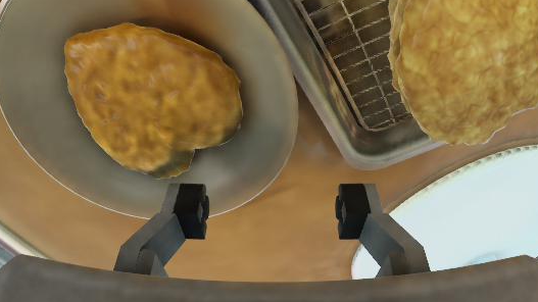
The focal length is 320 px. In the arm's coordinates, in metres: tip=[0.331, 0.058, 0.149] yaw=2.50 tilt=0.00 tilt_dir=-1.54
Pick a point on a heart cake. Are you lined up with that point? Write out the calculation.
Heart cake: pixel (516, 51)
Going straight down, the gripper lands at: (273, 93)
Offset right in the image ≈ 0.132 m
Offset up in the image ≈ 0.052 m
Image right, in the arm's axes = (cos(yaw), sin(yaw)) = (cos(2.50), sin(2.50)) = (-0.801, 0.598)
Image up, in the arm's axes = (-sin(yaw), cos(yaw)) = (-0.598, -0.801)
Move = offset right · image right + offset up · image up = 0.132 · (-0.801, 0.598) + 0.052 · (-0.598, -0.801) = (-0.137, 0.037) m
New position = tip + move = (0.331, 0.058) + (-0.137, 0.037) = (0.194, 0.095) m
Length of the move = √((-0.137)² + 0.037²) = 0.142 m
Lined up (within 0.02 m)? 0.142 ≥ 0.02, so no
